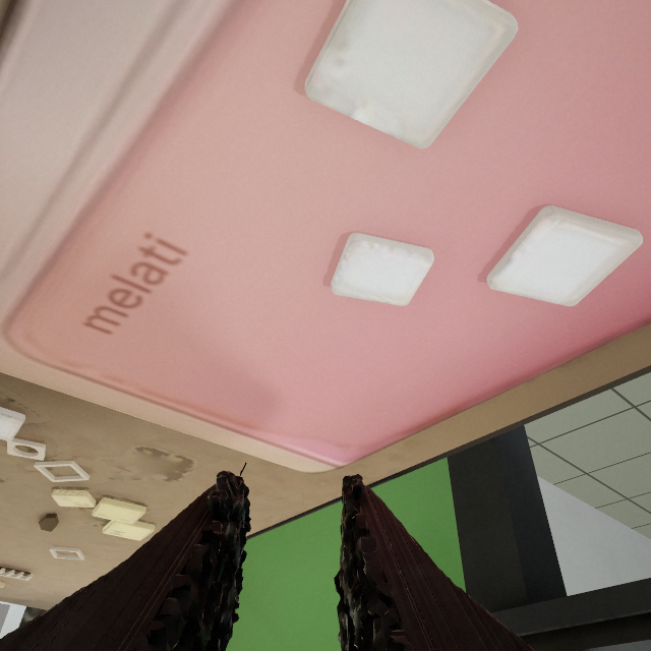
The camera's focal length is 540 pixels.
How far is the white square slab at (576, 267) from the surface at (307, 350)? A string stretched from the white square slab at (576, 267) to the surface at (307, 350) would measure 0.045 m.
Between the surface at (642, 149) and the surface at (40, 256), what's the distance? The direct distance between the surface at (642, 149) and the surface at (40, 256) works out to 0.079 m.
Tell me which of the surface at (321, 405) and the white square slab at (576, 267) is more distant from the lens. Comparing the surface at (321, 405) with the white square slab at (576, 267), the object at greater depth is the surface at (321, 405).
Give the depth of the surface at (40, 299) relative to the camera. As far as I can tell, the surface at (40, 299) is 0.083 m from the camera.
